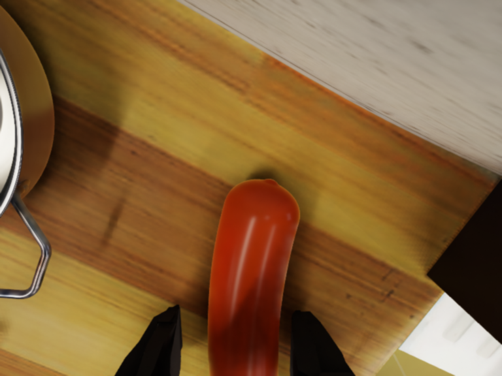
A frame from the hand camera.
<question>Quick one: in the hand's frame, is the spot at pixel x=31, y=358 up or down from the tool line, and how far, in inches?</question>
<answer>down 0.8in</answer>
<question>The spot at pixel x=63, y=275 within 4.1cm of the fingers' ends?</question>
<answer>no</answer>
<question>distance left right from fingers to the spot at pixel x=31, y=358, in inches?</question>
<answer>left 3.7in</answer>
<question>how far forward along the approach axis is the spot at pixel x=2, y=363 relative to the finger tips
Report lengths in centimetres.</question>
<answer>approx. 0.6cm</answer>
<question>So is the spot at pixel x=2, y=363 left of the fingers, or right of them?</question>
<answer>left</answer>
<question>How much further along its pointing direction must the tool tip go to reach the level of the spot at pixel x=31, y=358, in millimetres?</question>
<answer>approx. 6mm</answer>
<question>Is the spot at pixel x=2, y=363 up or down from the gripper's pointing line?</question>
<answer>down</answer>
